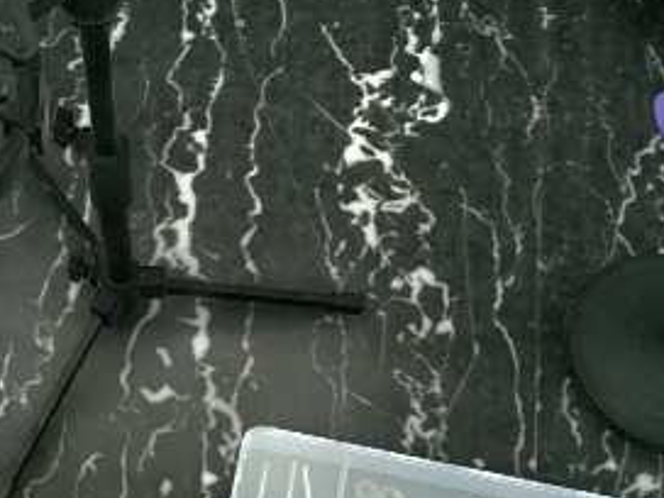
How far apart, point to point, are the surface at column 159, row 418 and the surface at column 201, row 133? About 17.0 cm
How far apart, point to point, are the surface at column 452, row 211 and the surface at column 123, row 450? About 22.4 cm
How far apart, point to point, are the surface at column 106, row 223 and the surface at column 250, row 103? About 18.6 cm
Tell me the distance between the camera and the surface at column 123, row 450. About 53.1 cm
